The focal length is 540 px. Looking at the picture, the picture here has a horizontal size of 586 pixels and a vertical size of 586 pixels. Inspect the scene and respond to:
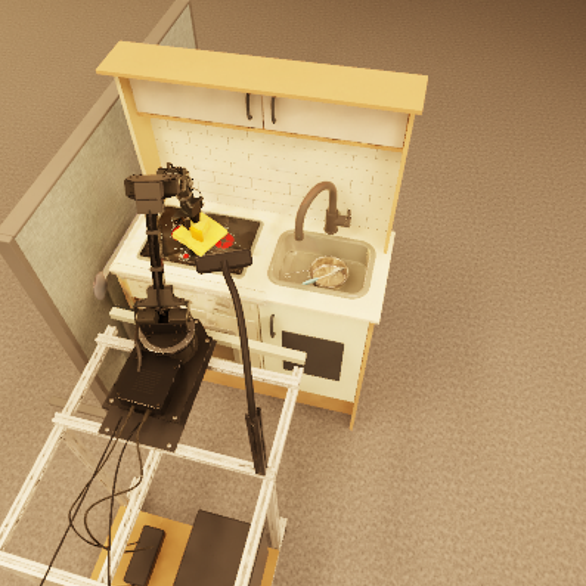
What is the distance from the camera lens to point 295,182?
131.6cm

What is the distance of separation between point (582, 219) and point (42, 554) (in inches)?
90.50

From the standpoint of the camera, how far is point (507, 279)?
2092mm

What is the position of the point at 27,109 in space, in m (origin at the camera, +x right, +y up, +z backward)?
(-1.399, 0.966, -2.769)

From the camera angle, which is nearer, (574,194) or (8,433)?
(8,433)

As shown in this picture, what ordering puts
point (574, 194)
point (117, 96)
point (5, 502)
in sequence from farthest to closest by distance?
point (574, 194) > point (5, 502) > point (117, 96)

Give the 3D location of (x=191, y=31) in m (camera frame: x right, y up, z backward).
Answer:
(-0.328, 0.836, -1.695)

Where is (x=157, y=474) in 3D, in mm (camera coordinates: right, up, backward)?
(-419, -550, -1652)

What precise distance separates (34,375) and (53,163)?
37.42 inches

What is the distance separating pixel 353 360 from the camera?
1.391 meters

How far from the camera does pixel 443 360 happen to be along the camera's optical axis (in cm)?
188.4

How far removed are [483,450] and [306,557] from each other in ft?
2.058

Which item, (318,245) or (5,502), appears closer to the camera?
(318,245)

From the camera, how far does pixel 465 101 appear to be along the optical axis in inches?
109.24

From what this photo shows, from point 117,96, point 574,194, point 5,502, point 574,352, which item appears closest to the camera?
point 117,96

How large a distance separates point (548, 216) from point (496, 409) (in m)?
0.954

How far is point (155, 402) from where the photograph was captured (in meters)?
1.012

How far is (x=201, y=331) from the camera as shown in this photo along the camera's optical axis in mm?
1151

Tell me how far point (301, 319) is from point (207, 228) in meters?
0.331

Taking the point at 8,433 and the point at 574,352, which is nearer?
the point at 8,433

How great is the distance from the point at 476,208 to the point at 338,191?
121.4 centimetres

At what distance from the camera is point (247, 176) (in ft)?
4.391

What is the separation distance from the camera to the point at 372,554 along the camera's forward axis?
1525 millimetres
